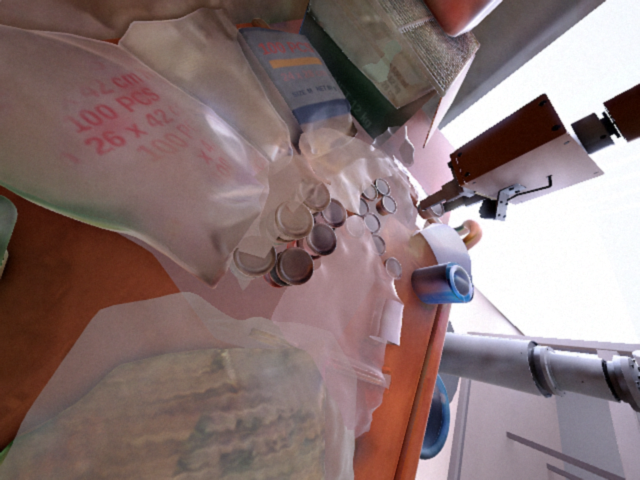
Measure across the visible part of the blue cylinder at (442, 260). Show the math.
Actual size: about 16.2 cm
Edge pixels: (442, 224), (442, 303)
Size in pixels = 303 - 224 = 79 px
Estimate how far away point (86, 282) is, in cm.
18.8
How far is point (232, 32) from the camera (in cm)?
33.1
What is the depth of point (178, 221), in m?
0.164
